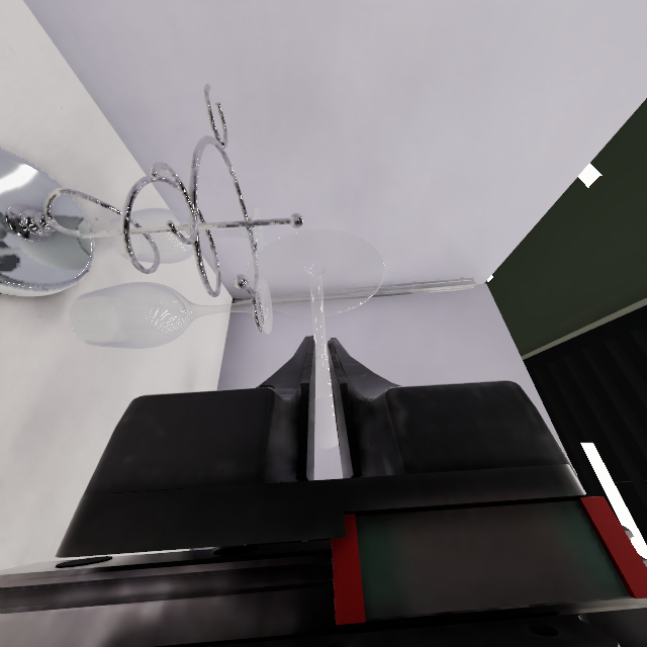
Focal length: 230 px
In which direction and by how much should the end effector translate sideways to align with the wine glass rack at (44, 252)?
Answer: 30.1 centimeters left
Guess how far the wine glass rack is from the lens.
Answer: 25.8 centimeters
